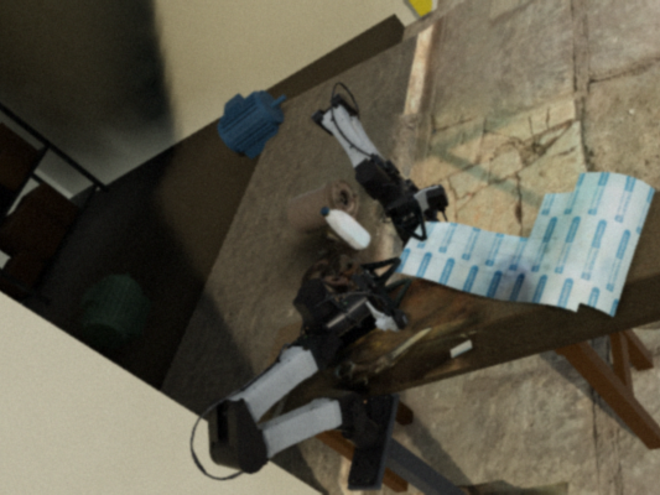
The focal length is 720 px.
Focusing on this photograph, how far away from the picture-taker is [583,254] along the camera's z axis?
1.335 metres

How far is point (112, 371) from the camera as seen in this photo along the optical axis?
1.630 meters

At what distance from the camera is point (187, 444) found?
172.9 centimetres

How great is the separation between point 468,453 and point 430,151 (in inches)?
53.61

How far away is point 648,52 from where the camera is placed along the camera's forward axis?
243.7 centimetres

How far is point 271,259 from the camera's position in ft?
9.932

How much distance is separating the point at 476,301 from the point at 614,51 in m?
1.457

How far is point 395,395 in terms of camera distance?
5.094 ft

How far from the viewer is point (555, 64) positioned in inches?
107.87

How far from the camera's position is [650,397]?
1.729 m

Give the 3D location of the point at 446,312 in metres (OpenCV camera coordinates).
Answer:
(0.261, 0.146, 1.612)

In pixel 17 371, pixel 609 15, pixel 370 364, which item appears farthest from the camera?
pixel 609 15

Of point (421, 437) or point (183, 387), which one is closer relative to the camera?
point (421, 437)

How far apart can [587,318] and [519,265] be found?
16.1cm

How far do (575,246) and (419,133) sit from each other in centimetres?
175.8

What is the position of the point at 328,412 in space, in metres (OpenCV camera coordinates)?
(-0.002, 0.323, 1.406)

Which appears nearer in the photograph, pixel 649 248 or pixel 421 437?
pixel 649 248
